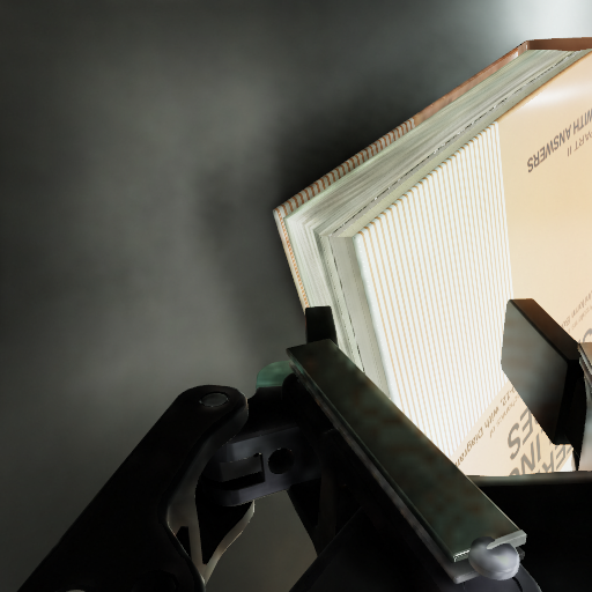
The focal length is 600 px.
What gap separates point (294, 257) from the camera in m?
0.214

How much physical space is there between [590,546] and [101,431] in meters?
0.138

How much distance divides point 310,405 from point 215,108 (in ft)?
0.353

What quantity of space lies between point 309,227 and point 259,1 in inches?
2.78

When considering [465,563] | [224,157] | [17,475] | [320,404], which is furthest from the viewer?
[224,157]

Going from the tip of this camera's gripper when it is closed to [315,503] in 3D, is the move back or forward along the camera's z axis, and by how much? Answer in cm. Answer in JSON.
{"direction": "back", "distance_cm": 5.4}

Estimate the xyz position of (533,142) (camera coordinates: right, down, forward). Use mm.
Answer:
(96, -62, 242)

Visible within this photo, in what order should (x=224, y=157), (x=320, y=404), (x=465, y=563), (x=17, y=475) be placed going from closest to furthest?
1. (x=465, y=563)
2. (x=320, y=404)
3. (x=17, y=475)
4. (x=224, y=157)

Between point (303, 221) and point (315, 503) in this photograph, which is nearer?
point (315, 503)

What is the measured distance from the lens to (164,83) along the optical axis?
0.168 m

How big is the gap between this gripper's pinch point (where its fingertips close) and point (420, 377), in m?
0.053

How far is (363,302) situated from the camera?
193 millimetres

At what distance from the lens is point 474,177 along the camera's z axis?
0.708 feet

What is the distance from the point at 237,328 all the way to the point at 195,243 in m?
0.036

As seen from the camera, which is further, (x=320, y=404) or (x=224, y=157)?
(x=224, y=157)

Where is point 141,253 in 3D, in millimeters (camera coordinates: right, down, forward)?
(-45, -12, 174)

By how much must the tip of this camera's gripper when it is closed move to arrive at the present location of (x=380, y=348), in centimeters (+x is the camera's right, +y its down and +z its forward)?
(-0.6, 0.6, 2.7)

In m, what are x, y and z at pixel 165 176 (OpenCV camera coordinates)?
(-0.038, -0.035, 0.174)

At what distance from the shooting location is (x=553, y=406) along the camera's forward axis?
0.134 metres

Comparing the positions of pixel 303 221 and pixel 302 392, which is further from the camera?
pixel 303 221

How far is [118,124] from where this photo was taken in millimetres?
161

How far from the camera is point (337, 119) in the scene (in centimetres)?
21.9

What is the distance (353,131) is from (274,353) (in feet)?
0.291

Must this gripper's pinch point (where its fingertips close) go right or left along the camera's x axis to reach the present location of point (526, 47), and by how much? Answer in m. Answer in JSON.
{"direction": "right", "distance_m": 0.082}

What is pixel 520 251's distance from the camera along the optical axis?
255 millimetres

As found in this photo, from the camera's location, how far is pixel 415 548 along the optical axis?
74mm

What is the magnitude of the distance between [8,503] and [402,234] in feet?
0.452
